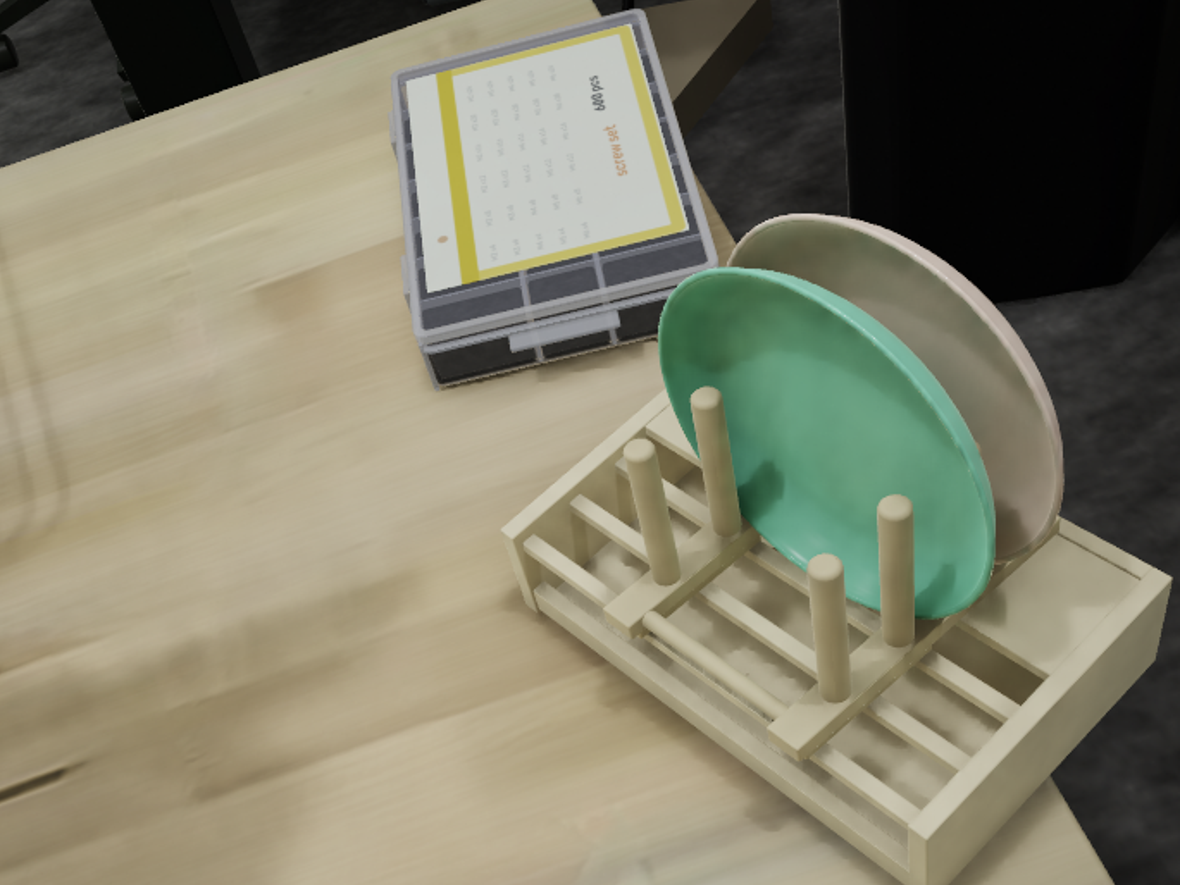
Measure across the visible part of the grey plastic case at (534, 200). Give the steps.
Actual size: about 12.7 cm
Endpoints: (404, 234), (688, 161)
Apparent size = sqrt((688 - 404)^2 + (234 - 161)^2) = 293 px
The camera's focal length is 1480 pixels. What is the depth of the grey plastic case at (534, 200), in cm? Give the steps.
Depth = focal length * actual size / apparent size = 1480 * 12.7 / 293 = 64.2 cm
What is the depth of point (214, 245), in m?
0.73
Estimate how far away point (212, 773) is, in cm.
53.7
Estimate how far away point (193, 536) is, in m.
0.61
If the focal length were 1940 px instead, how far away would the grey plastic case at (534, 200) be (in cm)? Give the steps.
Depth = focal length * actual size / apparent size = 1940 * 12.7 / 293 = 84.1 cm
